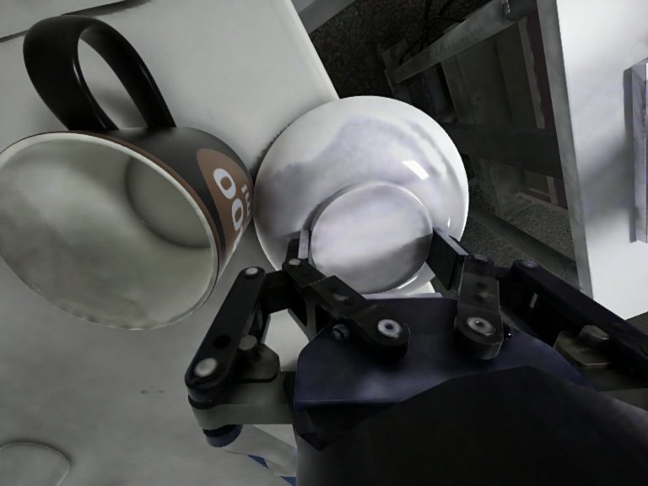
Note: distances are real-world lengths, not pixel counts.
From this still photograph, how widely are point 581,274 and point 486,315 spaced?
53.2 cm

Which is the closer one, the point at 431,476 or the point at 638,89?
the point at 431,476

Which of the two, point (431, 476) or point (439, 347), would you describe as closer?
point (431, 476)

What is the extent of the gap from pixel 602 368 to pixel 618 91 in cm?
40.6

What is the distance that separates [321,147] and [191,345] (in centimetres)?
22.7

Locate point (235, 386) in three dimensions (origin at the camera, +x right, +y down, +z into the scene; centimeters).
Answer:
(-2.5, 4.1, 7.5)

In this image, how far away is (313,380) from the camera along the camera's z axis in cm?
6.8

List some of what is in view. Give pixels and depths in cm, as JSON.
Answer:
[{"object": "black mug", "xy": [186, 189], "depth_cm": 10.2}]

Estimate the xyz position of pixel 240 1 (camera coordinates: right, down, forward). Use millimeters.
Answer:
(-46, -134, 148)

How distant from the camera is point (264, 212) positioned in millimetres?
171

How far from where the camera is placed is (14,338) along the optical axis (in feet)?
0.809

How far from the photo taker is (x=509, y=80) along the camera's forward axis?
660 mm

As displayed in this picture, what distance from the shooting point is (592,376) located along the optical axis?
7.6 cm

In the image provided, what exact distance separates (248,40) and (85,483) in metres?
0.563

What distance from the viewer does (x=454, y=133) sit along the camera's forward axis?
73.8 centimetres

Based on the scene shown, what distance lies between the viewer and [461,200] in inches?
6.51

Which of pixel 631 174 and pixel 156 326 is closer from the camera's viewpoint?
pixel 156 326

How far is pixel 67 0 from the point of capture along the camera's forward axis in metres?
0.140
